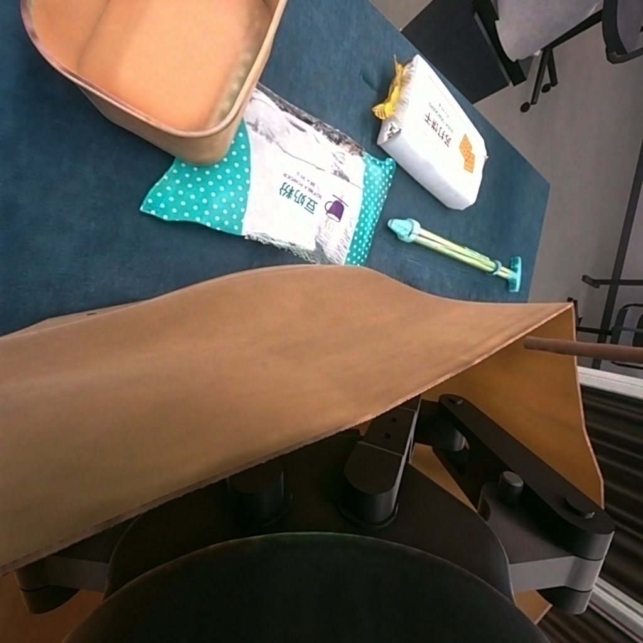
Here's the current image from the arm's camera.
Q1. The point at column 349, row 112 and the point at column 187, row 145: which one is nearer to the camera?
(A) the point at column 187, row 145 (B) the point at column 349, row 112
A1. A

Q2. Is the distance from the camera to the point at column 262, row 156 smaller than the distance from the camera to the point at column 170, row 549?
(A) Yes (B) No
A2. B

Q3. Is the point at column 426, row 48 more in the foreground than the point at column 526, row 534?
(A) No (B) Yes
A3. A

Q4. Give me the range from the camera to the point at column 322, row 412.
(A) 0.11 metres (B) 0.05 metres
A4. B

